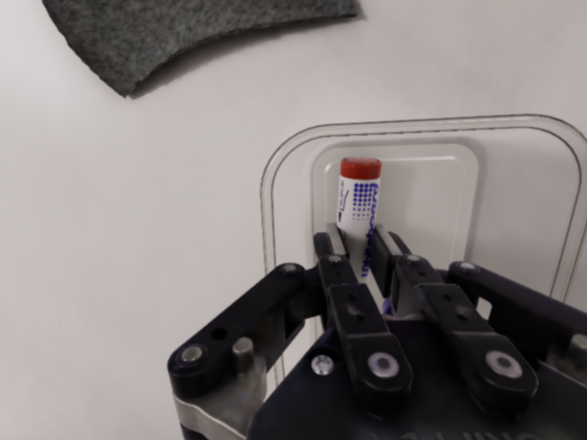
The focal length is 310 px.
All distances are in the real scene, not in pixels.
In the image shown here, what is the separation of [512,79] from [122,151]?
20.0 centimetres

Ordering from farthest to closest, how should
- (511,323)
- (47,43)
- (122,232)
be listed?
(122,232), (47,43), (511,323)

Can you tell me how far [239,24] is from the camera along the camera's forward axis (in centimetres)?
13.2

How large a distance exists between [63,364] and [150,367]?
0.081 m

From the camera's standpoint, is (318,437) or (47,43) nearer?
(318,437)

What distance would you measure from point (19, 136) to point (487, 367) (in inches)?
9.74

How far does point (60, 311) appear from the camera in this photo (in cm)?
23.1

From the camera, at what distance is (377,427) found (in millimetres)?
63

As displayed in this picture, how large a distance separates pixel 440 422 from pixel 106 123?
0.196 meters

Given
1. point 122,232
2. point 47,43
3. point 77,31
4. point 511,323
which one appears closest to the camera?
point 511,323

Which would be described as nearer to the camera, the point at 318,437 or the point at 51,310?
the point at 318,437

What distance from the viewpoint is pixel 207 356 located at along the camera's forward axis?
7.8 centimetres

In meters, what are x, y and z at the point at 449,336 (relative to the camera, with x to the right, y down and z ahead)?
(0.039, 0.029, 0.078)

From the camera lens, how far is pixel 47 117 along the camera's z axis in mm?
173

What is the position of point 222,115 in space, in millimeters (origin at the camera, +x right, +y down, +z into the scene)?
(-37, -54, 159)

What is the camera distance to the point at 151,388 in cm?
24.9

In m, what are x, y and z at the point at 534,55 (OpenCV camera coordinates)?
(0.102, -0.070, 0.131)

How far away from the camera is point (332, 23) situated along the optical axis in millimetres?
137

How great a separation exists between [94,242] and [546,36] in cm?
26.5

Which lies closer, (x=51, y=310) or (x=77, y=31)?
(x=77, y=31)

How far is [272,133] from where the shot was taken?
0.159 meters

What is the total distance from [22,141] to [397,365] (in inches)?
9.09

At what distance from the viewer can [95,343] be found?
23.9 cm
